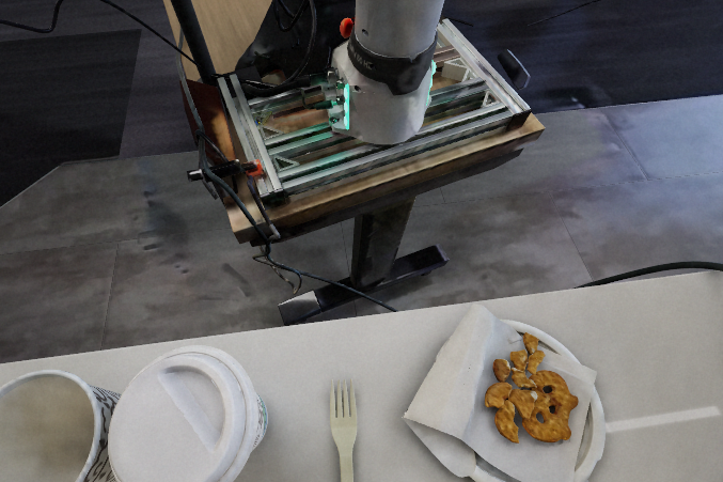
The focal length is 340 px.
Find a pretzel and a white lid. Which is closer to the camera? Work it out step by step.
Pretzel: at (504, 425), depth ~ 28.9 cm
White lid: at (179, 456), depth ~ 18.9 cm
Compare the depths: 18.9 < 28.9
Answer: white lid
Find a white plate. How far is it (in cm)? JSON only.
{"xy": [593, 432], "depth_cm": 29.2}
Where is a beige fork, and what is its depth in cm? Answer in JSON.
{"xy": [340, 426], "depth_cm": 30.8}
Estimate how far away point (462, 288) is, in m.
1.29
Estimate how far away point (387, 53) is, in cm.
43.9
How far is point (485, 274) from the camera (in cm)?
131.2
